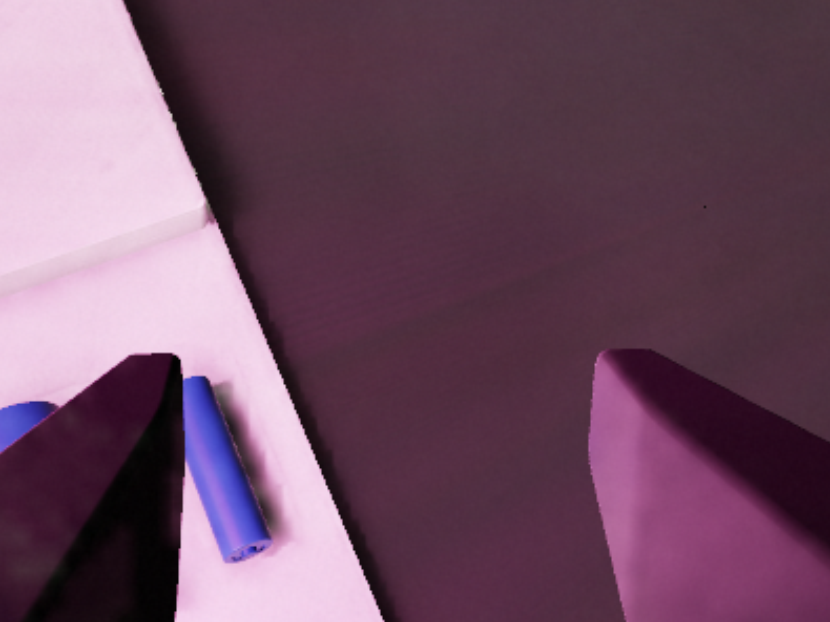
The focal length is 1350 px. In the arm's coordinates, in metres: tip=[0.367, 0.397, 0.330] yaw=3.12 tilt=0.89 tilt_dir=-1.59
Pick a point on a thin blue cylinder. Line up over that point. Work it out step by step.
Thin blue cylinder: at (242, 536)
Spot straight below the gripper: below the image
Gap right in the image ≈ -0.019 m
Gap up in the image ≈ 0.059 m
Image right, in the arm's axes = (cos(yaw), sin(yaw)) = (cos(3.12), sin(3.12)) = (-1.000, 0.022)
Image up, in the arm's axes = (-sin(yaw), cos(yaw)) = (-0.022, -1.000)
Move = gap right * image right + gap up * image up = -0.019 * (-1.000, 0.022) + 0.059 * (-0.022, -1.000) = (0.018, -0.059) m
New position = tip + move = (0.367, 0.397) + (0.018, -0.059) = (0.385, 0.338) m
Length of the move = sqrt(0.018^2 + (-0.059)^2) = 0.062 m
Already lined up (within 0.02 m)? 0.062 >= 0.02, so no
